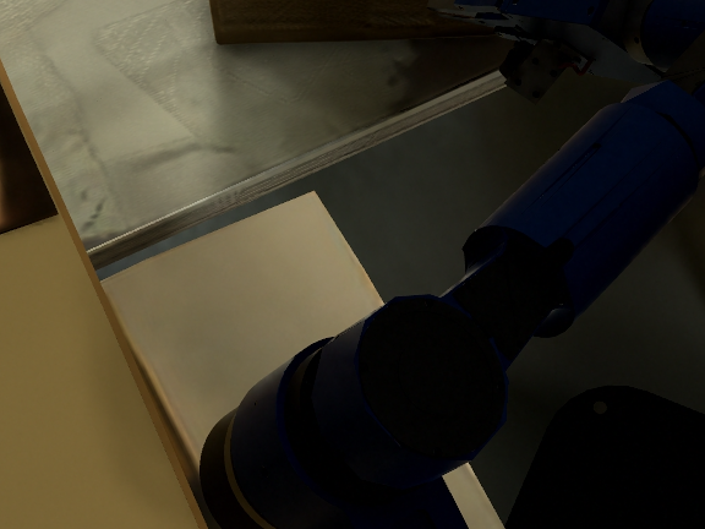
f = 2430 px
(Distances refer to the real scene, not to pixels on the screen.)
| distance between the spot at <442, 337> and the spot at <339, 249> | 1.7 ft. |
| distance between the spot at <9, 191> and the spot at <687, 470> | 3.3 ft. |
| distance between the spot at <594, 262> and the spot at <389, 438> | 0.4 ft. |
